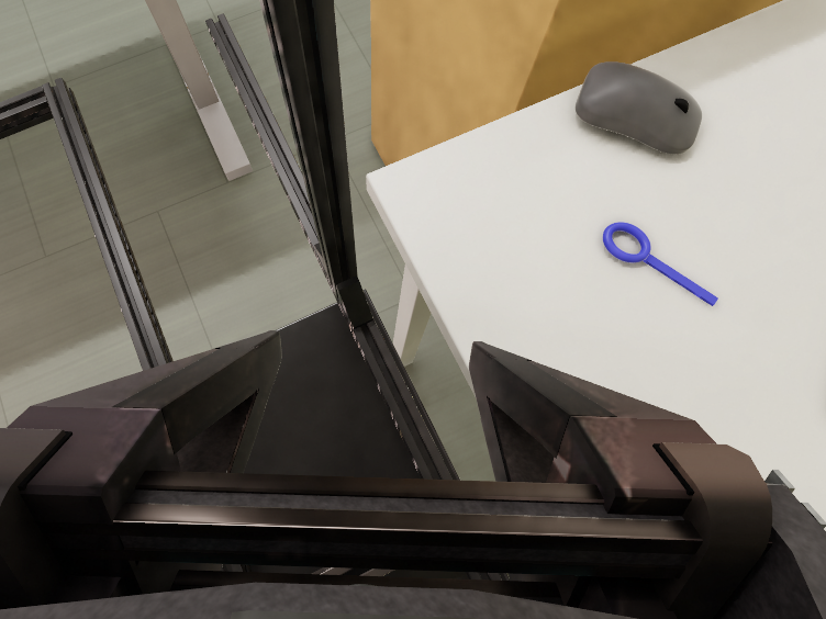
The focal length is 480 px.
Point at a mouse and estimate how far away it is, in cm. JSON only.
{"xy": [638, 96], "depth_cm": 43.2}
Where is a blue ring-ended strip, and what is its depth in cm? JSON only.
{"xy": [640, 256], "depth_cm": 42.4}
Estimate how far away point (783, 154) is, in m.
0.457
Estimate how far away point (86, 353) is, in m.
1.172
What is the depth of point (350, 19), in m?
1.414
